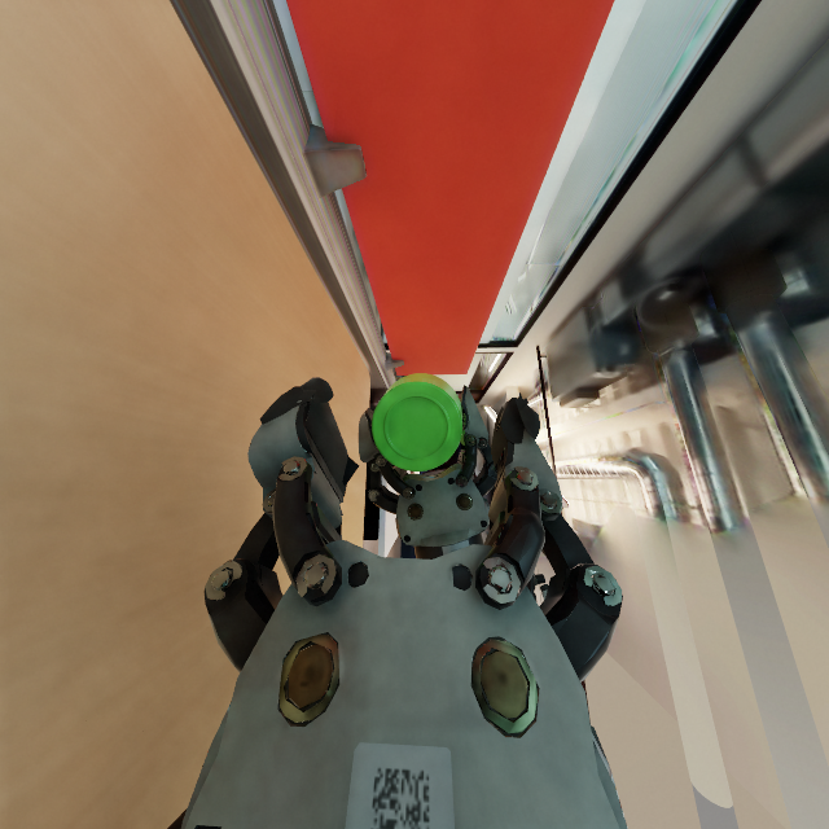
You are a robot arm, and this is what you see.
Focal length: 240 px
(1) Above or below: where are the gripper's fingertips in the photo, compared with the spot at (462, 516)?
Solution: In the photo, the gripper's fingertips are above the spot at (462, 516).
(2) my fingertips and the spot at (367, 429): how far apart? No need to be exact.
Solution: 7 centimeters, roughly.
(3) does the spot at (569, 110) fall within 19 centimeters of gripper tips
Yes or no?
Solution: no
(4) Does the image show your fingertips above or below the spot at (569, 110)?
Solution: The fingertips appear below the spot at (569, 110) in the image.
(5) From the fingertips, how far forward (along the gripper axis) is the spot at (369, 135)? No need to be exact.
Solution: 37 centimeters forward.
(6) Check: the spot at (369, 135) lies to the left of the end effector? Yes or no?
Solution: yes
